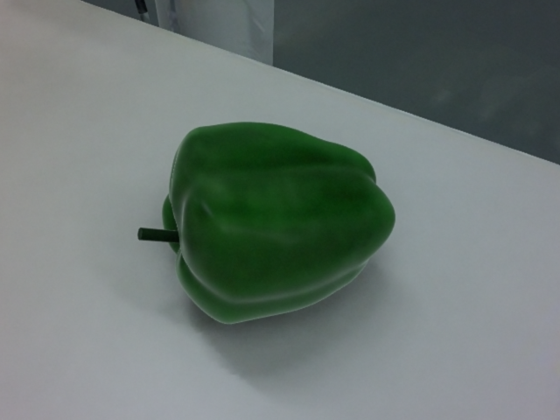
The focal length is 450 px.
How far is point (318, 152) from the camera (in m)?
0.177
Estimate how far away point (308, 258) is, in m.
0.149
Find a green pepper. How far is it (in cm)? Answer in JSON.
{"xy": [274, 251], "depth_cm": 14.3}
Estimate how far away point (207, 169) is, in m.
0.157
